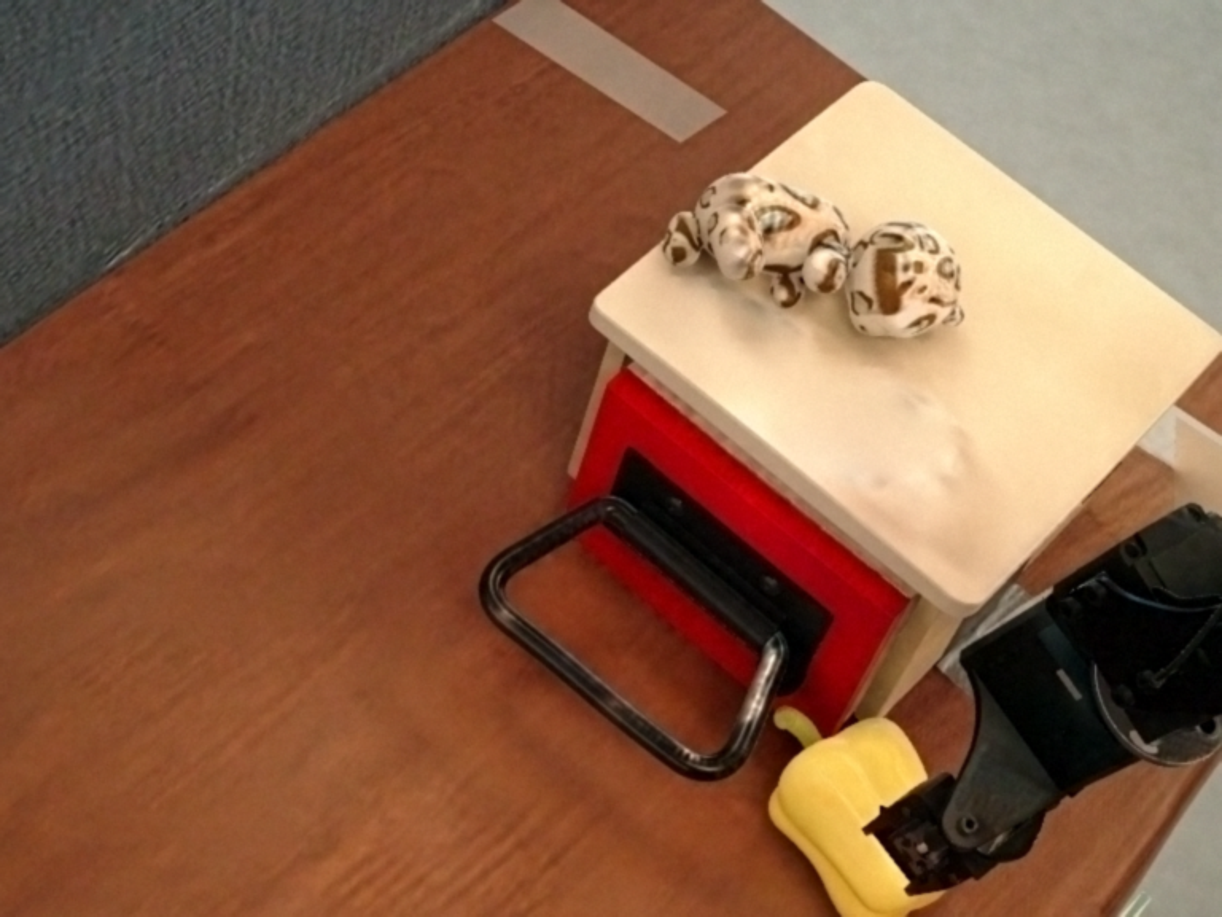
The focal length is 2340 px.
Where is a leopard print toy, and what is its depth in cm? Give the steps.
Position in the image: (742, 233)
Edge pixels: (676, 214), (957, 297)
Size in the image = √((957 − 676)² + (297 − 214)²) = 293 px
Actual size ≈ 9.1 cm
Depth = focal length × actual size / size in the image = 2340 × 9.1 / 293 = 72.7 cm
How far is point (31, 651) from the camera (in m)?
0.732
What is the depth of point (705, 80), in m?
0.926
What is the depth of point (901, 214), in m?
0.766
